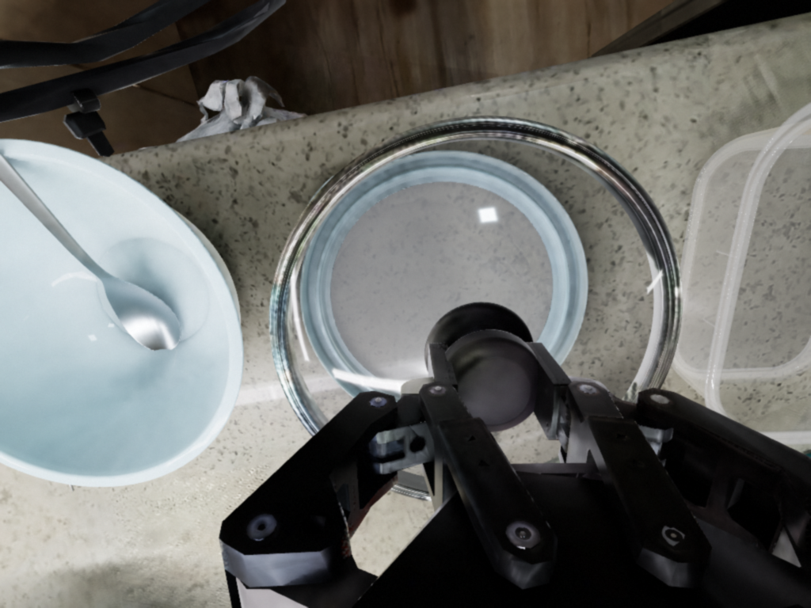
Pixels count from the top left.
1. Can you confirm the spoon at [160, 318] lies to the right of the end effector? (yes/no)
No
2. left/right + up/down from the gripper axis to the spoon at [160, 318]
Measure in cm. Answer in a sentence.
Move 20.3 cm left and 1.9 cm down.
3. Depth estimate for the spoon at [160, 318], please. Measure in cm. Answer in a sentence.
It's about 28.0 cm away.
